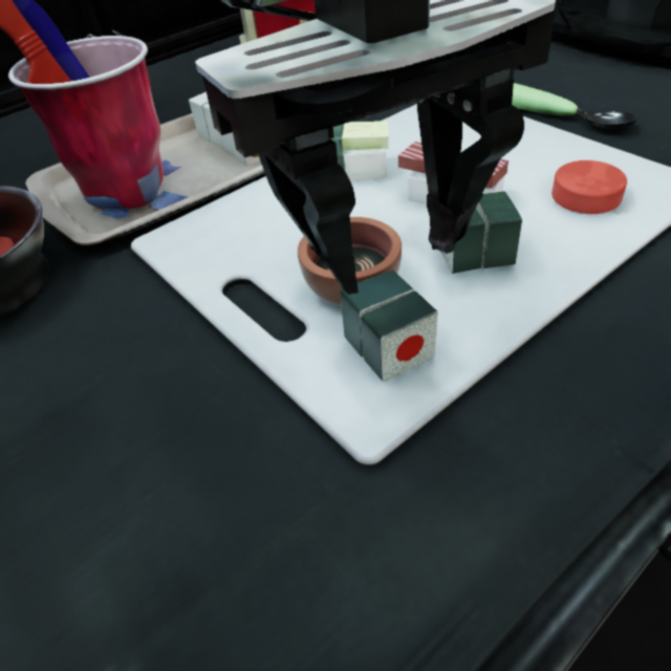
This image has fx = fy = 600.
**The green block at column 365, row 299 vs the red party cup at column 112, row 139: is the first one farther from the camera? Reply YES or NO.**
NO.

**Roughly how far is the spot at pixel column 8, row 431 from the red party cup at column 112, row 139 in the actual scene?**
22.8 centimetres.

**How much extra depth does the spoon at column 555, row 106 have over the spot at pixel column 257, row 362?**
19.2 centimetres.

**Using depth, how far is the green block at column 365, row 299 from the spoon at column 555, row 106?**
34.5 centimetres.

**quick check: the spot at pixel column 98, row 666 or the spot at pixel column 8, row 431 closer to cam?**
The spot at pixel column 98, row 666.

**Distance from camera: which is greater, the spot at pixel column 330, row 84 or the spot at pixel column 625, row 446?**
The spot at pixel column 625, row 446.

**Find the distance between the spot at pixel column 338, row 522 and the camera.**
28.8 centimetres.

